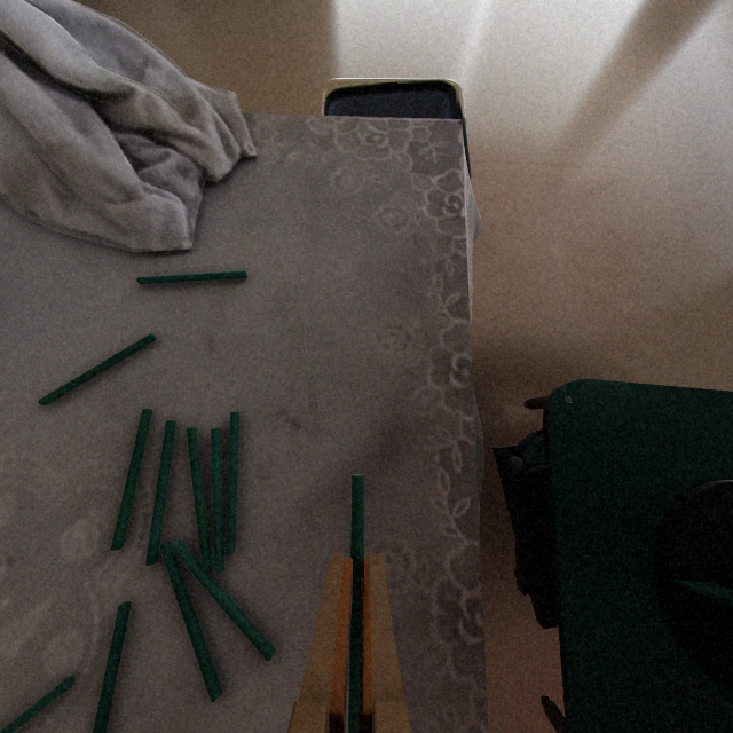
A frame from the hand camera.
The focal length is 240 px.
Compare the depth of the spot at (574, 507) and the green stick near (116, 359); which is closer to the camera?
A. the green stick near (116, 359)
B. the spot at (574, 507)
A.
Camera-wise, the spot at (9, 204) or the spot at (598, 493), which is closer?
A. the spot at (598, 493)
B. the spot at (9, 204)
B.
Please report the distance between the lens and the spot at (515, 460).
A. 980 mm
B. 260 mm
C. 505 mm
C.
How far is the spot at (18, 10) from where the picture was taken?
A. 264 mm
B. 60 mm
C. 29 mm
D. 126 mm
D.
How far does the green stick near (116, 359) sit from the spot at (9, 204)?
A. 310 mm
B. 566 mm
C. 170 mm
C.
Give an estimate of the distance between the spot at (677, 477) and the spot at (598, 493).
A. 402 mm
B. 214 mm
C. 114 mm
C.
How far is the spot at (703, 655) from me, looking through this camera?
A. 280 mm
B. 160 mm
A.
Depth reading at the spot at (677, 477)?
A. 211 mm
B. 334 mm
B.
